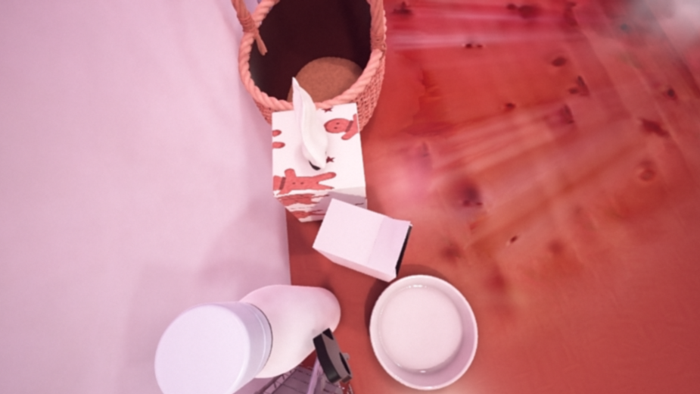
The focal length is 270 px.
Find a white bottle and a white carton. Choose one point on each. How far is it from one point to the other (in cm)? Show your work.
White bottle: pixel (285, 319), depth ≈ 19.1 cm
White carton: pixel (362, 234), depth ≈ 27.0 cm
Offset across the image ≈ 7.8 cm
Depth offset = 27.0 − 19.1 = 7.9 cm
Straight-line distance = √(offset across the image² + depth offset²) = √(7.8² + 7.9²) = 11.1 cm
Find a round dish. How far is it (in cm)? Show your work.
Pixel: (403, 329)
Edge pixels: (370, 332), (477, 332)
Size in the image = 477 − 370 = 107 px
True size ≈ 13.8 cm
Distance = focal length × true size ÷ size in the image = 270 × 13.8 ÷ 107 = 34.8 cm
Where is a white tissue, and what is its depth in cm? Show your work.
Pixel: (306, 107)
Edge pixels: (303, 89), (319, 167)
Size in the image = √((319 − 303)² + (167 − 89)²) = 80 px
True size ≈ 8.0 cm
Distance = focal length × true size ÷ size in the image = 270 × 8.0 ÷ 80 = 27.0 cm
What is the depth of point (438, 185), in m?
0.43
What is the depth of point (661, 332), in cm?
36.3
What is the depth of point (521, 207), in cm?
41.7
